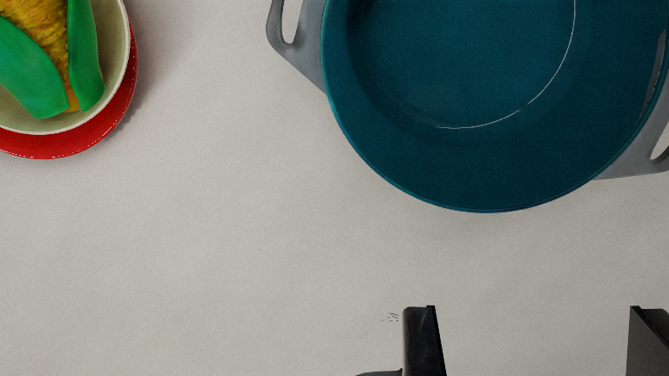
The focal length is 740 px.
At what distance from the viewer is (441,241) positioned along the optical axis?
0.348 metres

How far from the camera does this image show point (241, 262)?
0.358 m

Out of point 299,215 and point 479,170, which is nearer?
point 479,170

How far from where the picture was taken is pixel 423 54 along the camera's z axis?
320mm

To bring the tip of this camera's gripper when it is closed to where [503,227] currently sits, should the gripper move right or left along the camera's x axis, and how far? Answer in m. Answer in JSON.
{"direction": "right", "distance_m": 0.035}

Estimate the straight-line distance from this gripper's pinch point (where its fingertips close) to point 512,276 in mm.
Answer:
189

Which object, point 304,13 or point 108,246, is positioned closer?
point 304,13

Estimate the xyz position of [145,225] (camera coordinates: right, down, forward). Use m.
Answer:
(-0.091, 0.018, 0.355)

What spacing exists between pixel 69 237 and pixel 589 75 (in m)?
0.250

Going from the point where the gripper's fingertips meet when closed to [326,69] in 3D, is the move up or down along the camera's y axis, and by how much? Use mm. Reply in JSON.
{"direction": "up", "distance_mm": 74}

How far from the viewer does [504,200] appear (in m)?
0.261

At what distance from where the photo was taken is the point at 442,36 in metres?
0.317

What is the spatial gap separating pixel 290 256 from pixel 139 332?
8.9 centimetres

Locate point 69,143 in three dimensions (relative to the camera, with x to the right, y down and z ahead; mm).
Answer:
(-120, -20, 336)

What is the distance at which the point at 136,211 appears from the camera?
0.353 metres

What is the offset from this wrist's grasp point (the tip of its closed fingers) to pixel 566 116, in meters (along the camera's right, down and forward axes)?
(0.051, -0.064, 0.133)

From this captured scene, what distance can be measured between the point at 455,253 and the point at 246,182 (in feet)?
0.340

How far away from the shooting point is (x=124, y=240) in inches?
14.12

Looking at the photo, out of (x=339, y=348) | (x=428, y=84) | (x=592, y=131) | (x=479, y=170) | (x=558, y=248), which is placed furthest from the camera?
(x=339, y=348)

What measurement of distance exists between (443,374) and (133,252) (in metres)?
0.256

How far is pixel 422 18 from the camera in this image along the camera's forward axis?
12.40 inches

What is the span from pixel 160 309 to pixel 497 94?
193 mm

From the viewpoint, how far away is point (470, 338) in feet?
1.191

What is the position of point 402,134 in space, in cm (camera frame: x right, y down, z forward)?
(2.9, -2.3, 31.4)

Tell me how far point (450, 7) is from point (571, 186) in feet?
0.337

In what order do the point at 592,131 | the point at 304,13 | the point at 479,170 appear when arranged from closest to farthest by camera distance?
the point at 304,13
the point at 592,131
the point at 479,170

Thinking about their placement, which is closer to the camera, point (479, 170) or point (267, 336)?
point (479, 170)
